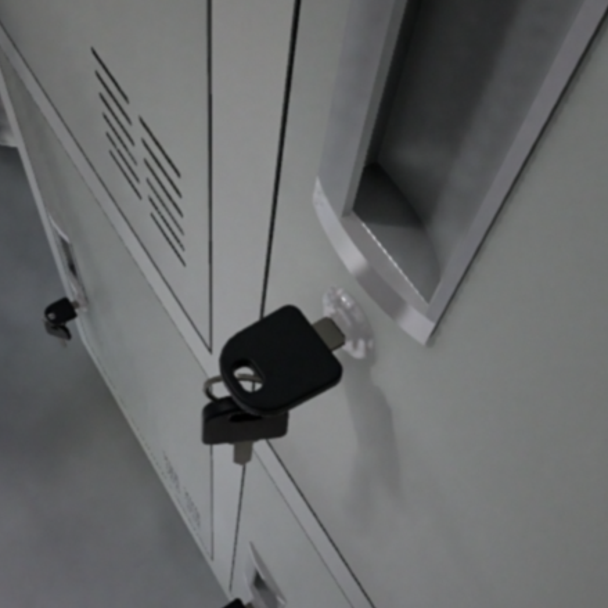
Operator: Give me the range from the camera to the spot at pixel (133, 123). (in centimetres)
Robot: 27.6
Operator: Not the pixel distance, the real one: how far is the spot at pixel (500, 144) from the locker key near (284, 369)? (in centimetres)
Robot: 7.5
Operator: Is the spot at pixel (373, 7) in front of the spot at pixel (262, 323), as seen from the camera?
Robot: Yes
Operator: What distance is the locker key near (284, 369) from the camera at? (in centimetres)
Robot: 17.7
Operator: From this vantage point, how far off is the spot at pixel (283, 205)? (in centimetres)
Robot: 19.1
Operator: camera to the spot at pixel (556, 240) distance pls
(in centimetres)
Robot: 11.1
